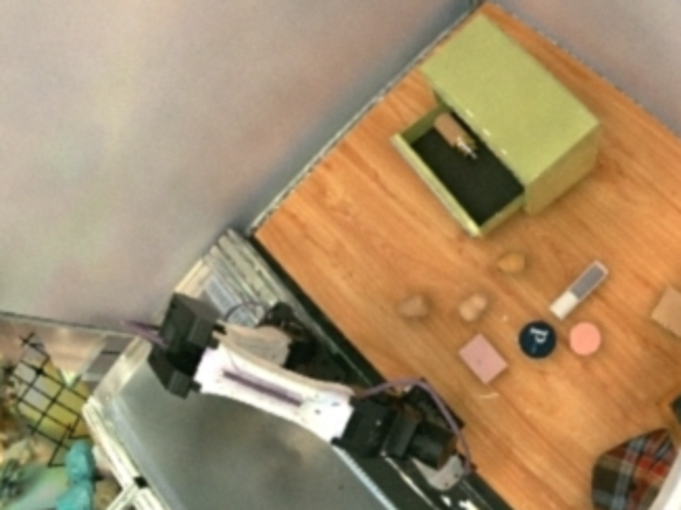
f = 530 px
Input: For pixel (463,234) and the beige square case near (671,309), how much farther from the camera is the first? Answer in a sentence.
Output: Taking the beige square case near (671,309) as the reference, pixel (463,234) is farther away by 6.7 inches.
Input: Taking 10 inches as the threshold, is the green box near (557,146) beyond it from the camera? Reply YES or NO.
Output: YES
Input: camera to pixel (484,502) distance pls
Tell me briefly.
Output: The image puts pixel (484,502) at a depth of 32.7 inches.
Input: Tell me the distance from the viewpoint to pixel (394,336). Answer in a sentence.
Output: From the look of it, pixel (394,336) is 37.0 inches from the camera.
